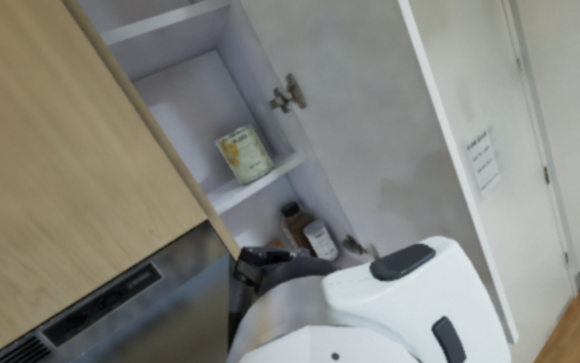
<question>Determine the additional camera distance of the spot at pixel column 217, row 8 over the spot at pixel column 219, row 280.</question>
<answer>Looks like 8.3 cm.</answer>
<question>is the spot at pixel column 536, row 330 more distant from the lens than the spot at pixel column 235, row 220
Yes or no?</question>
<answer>yes</answer>
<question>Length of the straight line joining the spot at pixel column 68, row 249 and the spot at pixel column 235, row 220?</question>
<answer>39.5 cm or so.</answer>
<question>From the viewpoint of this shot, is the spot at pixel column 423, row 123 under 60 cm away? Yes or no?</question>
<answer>yes</answer>
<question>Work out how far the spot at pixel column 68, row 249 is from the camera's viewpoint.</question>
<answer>Somewhere near 37.2 cm.</answer>
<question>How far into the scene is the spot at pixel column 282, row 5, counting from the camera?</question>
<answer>Roughly 39.0 cm from the viewpoint.</answer>
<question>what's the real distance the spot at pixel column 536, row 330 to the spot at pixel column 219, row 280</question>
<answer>~196.5 cm</answer>
